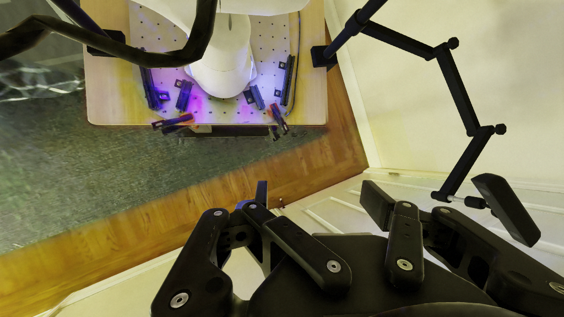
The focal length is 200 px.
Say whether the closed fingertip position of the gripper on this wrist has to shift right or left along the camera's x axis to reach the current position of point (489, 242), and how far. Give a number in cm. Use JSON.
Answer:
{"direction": "right", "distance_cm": 6.5}

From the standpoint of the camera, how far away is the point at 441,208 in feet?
0.373

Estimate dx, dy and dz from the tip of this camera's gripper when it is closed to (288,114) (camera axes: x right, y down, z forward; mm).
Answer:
(-6, -159, 448)

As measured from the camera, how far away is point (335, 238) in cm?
9.2

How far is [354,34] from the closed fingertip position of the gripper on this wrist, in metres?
0.493

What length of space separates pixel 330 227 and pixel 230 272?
0.517 meters

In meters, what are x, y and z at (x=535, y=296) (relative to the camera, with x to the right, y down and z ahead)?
(0.083, 0.045, 0.065)

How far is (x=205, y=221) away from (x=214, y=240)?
14 millimetres

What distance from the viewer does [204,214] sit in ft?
0.344

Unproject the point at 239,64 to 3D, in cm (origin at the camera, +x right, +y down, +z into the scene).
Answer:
(-8.8, -19.5, 41.3)

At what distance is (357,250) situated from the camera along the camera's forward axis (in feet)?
0.280

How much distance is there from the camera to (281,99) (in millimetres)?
594

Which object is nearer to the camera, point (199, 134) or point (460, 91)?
point (460, 91)

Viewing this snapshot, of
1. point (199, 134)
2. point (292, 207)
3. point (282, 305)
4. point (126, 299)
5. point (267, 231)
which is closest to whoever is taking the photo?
point (282, 305)

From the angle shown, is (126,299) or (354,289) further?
(126,299)

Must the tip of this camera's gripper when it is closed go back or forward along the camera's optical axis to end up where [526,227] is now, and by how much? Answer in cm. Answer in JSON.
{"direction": "forward", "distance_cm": 18.6}

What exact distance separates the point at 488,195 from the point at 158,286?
4.253 ft

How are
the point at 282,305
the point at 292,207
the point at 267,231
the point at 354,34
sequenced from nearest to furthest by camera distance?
the point at 282,305 < the point at 267,231 < the point at 354,34 < the point at 292,207

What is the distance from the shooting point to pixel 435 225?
110mm

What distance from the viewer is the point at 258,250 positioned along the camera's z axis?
0.111 metres

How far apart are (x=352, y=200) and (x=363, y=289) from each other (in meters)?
1.251

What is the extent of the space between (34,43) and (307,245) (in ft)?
0.342

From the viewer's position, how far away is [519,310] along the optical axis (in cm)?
6.9

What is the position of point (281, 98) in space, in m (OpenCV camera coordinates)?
(-0.002, -0.181, 0.604)

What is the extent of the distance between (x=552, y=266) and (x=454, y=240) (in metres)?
0.687

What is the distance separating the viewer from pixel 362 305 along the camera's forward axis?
0.208 ft

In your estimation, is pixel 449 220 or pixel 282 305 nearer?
pixel 282 305
